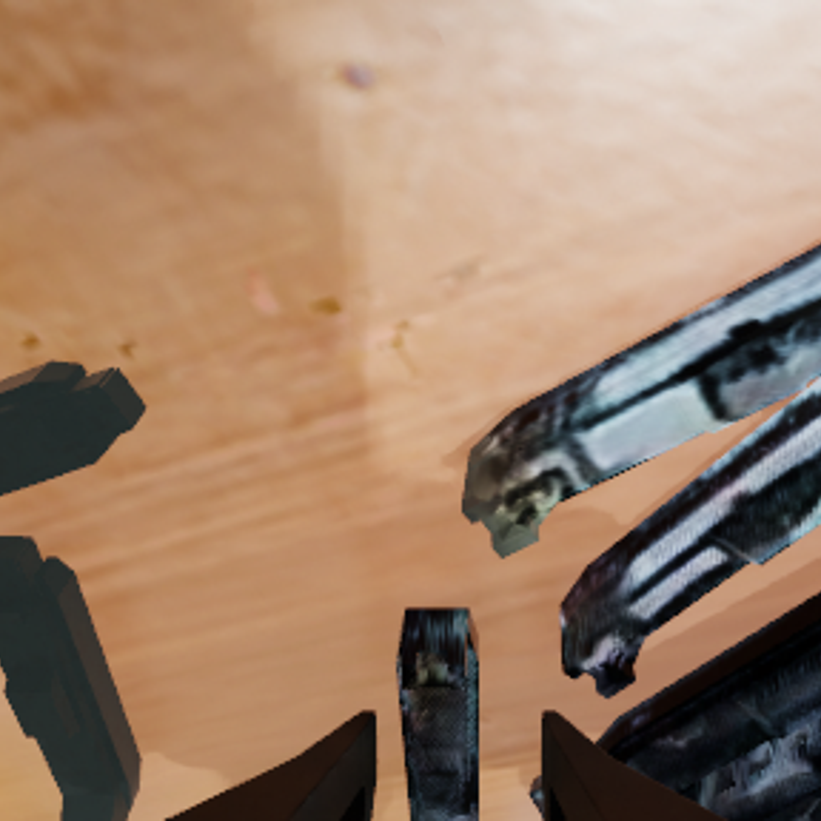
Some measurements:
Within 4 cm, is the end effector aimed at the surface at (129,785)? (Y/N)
N

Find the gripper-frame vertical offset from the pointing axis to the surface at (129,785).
1.6 cm down

